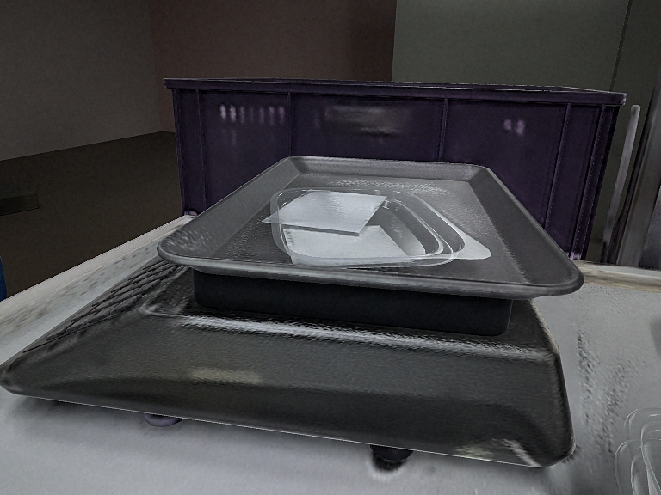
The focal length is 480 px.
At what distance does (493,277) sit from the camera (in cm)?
27.7

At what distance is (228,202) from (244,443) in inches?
6.83

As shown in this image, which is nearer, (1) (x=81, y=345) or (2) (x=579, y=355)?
(1) (x=81, y=345)

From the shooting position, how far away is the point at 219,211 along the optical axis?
1.133 feet

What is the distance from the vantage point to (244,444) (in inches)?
12.17

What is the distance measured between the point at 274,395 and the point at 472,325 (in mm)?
124

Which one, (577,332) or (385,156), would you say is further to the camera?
(385,156)

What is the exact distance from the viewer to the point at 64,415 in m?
0.331

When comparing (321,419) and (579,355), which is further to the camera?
(579,355)

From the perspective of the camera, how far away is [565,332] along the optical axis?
0.457m

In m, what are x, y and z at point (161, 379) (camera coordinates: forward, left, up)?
(0.295, 0.105, -0.082)

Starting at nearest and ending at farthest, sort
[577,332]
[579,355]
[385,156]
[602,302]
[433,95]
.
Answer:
1. [579,355]
2. [577,332]
3. [602,302]
4. [433,95]
5. [385,156]

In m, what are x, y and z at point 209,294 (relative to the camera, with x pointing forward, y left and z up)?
(0.298, 0.076, -0.029)

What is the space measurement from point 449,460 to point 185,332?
184 mm

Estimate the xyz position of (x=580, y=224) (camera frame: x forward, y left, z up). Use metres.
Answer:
(0.580, -0.305, 0.028)

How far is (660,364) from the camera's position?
40.8cm

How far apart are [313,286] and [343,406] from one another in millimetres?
72

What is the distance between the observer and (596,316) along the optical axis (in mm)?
489

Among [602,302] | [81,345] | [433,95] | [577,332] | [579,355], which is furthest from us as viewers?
[433,95]

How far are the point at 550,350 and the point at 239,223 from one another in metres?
0.224

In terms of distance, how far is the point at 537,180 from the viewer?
57.8cm

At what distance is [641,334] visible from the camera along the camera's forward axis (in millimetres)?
456

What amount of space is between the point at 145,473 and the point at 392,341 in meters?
0.168
